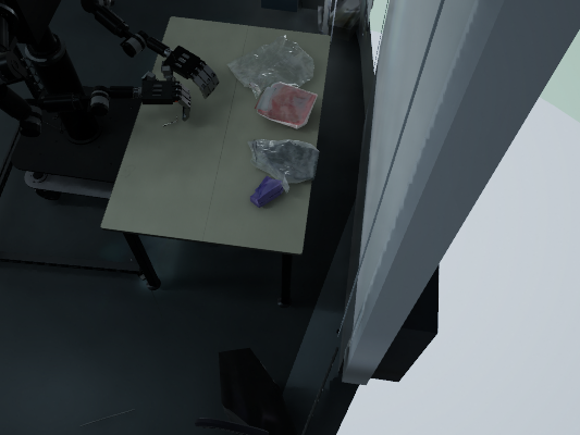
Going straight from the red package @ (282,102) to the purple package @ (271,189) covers 44 centimetres.
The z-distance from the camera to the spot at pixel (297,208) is 231 centimetres.
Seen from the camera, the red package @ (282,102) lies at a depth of 248 centimetres.
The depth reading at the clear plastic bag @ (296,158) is 237 centimetres.
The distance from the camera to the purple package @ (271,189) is 227 centimetres.
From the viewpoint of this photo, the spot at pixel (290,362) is 278 centimetres away.
